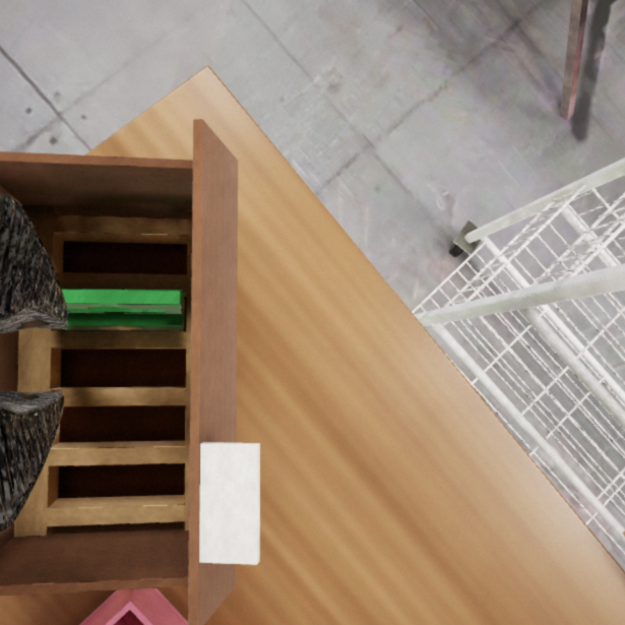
**Question:** Find the depth of pixel (279, 421). [mm]
**Answer:** Pixel (279, 421) sits 424 millimeters from the camera.

**Question:** What's farther from the viewpoint: pixel (10, 21) or the rack located at (570, 286)?
**Answer:** Between pixel (10, 21) and the rack located at (570, 286), the one lying at greater depth is pixel (10, 21).

**Question:** Which of pixel (458, 584) and pixel (619, 22) is at the front, depth-wise?
**Answer:** Between pixel (619, 22) and pixel (458, 584), the nearer to the camera turns out to be pixel (458, 584).

**Question:** What distance is there between the rack located at (570, 286) and pixel (279, 421)? [mm]
**Answer:** Pixel (279, 421) lies at a distance from the rack located at (570, 286) of about 307 millimeters.

